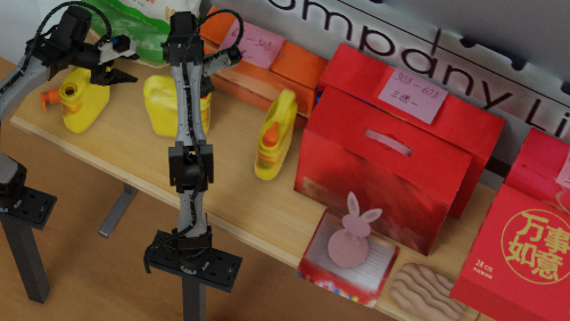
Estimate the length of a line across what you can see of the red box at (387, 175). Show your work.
True span ~ 35.6 cm
Endpoints: (302, 133), (450, 206)
Apparent span = sqrt((450 - 302)**2 + (206 - 133)**2) = 165 px
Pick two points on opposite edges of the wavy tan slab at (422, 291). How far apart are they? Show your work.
True span ~ 17.1 cm
Endpoints: (396, 277), (461, 313)
Apparent span = sqrt((461 - 396)**2 + (313 - 277)**2) = 74 px
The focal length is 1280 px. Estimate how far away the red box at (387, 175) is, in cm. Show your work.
Depth = focal length * true span / apparent span = 1280 * 35.6 / 165 = 276.2 cm
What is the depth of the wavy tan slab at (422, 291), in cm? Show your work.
Depth = focal length * true span / apparent span = 1280 * 17.1 / 74 = 295.8 cm
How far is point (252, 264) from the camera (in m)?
3.68
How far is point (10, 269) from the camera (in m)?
3.61
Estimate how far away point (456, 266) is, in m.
3.01
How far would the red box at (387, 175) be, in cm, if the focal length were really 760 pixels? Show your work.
Depth = focal length * true span / apparent span = 760 * 35.6 / 165 = 164.0 cm
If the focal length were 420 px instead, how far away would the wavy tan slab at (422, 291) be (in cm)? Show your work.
Depth = focal length * true span / apparent span = 420 * 17.1 / 74 = 97.1 cm
